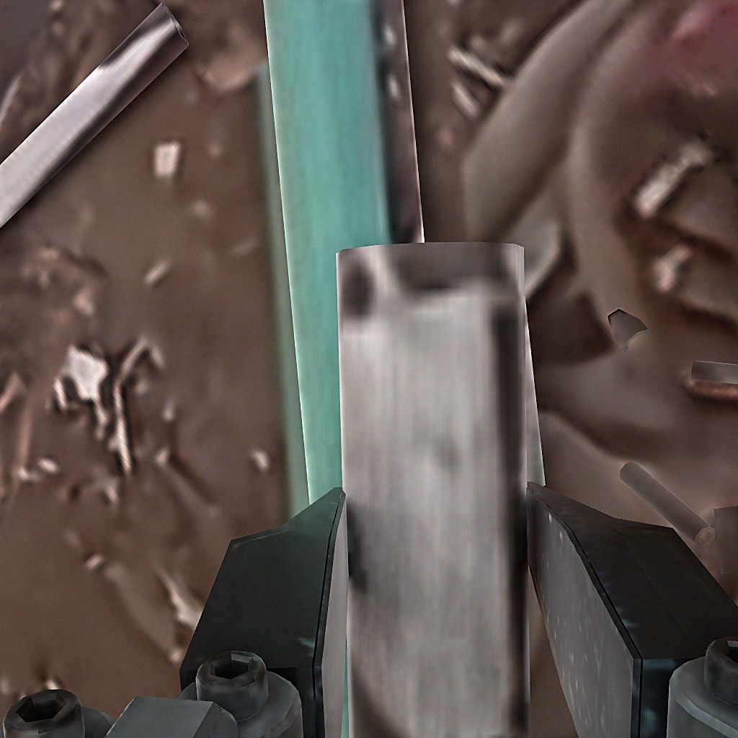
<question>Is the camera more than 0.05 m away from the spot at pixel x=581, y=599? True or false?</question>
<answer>true</answer>
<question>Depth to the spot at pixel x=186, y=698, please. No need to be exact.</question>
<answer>0.06 m</answer>
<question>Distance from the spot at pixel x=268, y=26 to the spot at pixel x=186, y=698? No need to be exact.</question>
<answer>0.16 m</answer>
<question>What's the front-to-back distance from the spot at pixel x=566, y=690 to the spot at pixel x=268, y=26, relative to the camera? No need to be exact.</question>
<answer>0.09 m</answer>
